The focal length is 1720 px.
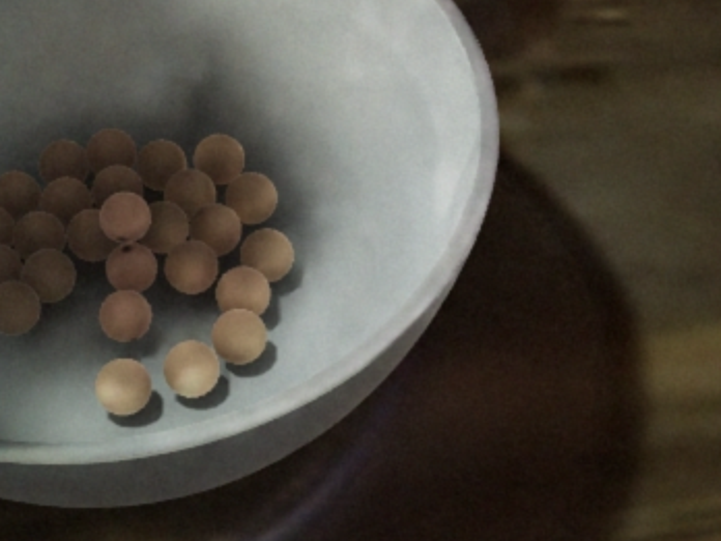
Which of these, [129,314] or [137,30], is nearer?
[129,314]

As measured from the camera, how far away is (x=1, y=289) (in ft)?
0.844

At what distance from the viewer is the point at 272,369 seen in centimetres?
25.7

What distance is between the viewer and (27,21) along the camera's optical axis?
0.921 ft

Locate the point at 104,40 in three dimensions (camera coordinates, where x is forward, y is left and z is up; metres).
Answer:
(0.285, 0.043, 0.038)

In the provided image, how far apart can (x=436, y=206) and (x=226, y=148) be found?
0.041 meters

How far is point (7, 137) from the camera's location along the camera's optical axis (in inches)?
11.10

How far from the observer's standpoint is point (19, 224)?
0.266m

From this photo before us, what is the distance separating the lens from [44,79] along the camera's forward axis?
284 mm

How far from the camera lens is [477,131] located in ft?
0.782

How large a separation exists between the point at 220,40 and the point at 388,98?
0.111 feet

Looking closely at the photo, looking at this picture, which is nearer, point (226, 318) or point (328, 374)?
point (328, 374)

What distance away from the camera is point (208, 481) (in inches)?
8.71

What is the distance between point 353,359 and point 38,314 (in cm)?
6.7

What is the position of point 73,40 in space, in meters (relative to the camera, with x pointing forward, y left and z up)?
(0.284, 0.048, 0.038)

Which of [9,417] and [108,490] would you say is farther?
[9,417]

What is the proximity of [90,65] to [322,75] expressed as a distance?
40 millimetres
